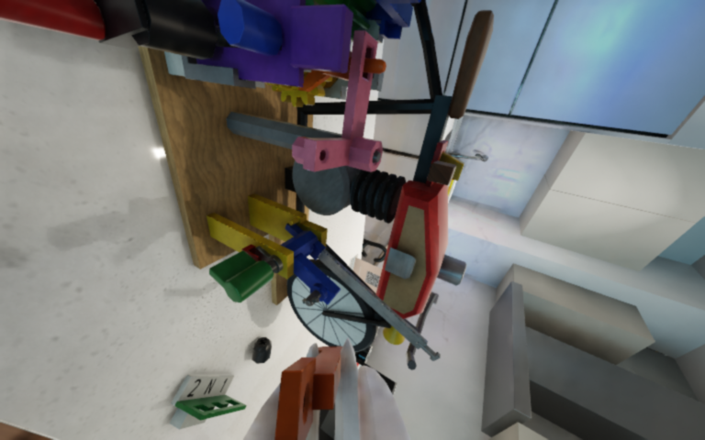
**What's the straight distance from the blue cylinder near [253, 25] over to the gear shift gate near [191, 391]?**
15.7 inches.

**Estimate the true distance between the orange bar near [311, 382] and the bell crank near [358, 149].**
5.4 inches.

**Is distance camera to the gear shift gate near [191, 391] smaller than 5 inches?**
No.

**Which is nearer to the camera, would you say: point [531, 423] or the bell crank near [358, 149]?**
The bell crank near [358, 149].

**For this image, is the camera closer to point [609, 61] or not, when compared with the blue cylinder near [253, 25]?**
No.

